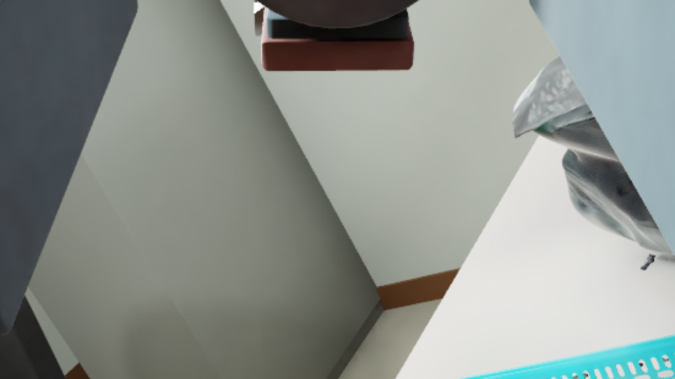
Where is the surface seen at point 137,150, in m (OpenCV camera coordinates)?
(-0.468, -0.090, 2.048)

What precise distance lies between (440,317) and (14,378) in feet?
1.546

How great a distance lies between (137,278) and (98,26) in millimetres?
2005

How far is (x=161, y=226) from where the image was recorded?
2.046 m

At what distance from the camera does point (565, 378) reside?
604mm

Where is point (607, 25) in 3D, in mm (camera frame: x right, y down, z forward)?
(25, -15, 81)

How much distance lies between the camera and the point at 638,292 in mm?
656

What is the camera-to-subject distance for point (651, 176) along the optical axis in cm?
7.1

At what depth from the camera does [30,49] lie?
2.60 inches

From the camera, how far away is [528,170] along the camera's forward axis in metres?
0.999

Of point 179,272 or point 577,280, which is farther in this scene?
point 179,272

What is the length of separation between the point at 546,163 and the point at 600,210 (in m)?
0.281

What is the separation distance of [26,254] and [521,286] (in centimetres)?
71.9

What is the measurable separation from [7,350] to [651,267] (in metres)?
0.647

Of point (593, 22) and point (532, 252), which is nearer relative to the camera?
point (593, 22)

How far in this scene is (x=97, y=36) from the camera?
8.7cm

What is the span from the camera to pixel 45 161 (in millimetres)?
69

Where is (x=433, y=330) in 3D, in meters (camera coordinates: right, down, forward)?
(0.083, 0.123, 0.761)

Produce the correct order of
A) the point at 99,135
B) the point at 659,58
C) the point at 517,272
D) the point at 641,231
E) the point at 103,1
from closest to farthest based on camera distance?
the point at 659,58 → the point at 103,1 → the point at 641,231 → the point at 517,272 → the point at 99,135

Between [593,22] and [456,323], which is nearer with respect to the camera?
[593,22]

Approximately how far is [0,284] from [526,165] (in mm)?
989

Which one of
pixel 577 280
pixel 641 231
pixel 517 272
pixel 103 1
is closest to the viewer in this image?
pixel 103 1

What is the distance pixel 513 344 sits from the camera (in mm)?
677
